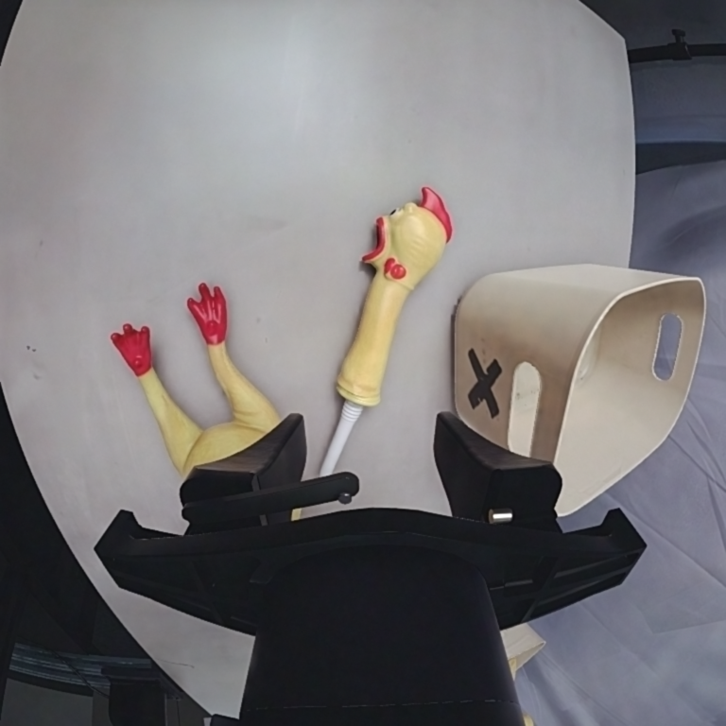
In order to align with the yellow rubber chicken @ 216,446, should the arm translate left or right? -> Left
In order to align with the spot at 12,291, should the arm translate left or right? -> Left
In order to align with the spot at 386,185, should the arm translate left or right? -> Right
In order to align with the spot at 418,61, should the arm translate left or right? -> Right
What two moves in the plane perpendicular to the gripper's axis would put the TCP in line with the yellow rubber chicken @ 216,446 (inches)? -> Left 4.0 in and down 1.6 in
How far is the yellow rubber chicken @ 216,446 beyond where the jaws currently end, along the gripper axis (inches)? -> 1.9 in
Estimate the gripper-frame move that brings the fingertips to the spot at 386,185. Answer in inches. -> Right 0.6 in, up 5.1 in and forward 5.4 in
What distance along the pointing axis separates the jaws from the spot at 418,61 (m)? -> 0.147 m
